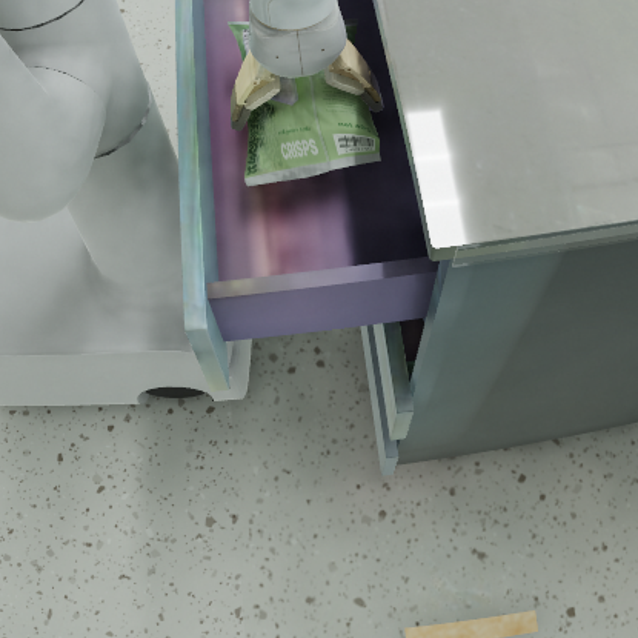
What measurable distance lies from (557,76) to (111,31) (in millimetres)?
438

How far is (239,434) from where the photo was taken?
56.30 inches

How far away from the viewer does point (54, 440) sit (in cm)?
142.9

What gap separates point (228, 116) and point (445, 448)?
641 millimetres

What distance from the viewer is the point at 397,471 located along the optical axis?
4.584ft

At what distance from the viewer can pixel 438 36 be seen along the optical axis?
0.67 m

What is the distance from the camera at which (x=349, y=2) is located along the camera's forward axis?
0.98 m

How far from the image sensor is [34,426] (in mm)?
1439

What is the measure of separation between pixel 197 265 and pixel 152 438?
2.574 feet

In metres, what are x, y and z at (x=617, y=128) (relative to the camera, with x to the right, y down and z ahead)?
(0.250, -0.150, 0.628)

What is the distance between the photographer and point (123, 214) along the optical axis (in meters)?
0.99

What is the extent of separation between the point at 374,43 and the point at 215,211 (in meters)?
0.30

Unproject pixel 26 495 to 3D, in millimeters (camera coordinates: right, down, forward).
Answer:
(-519, 336, 1389)

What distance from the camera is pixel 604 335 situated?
2.824 feet

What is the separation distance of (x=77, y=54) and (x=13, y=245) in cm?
61.5

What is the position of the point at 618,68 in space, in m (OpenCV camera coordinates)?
(0.267, -0.210, 0.652)

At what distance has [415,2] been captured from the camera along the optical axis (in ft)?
2.25

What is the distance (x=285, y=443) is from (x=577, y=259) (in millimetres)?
856
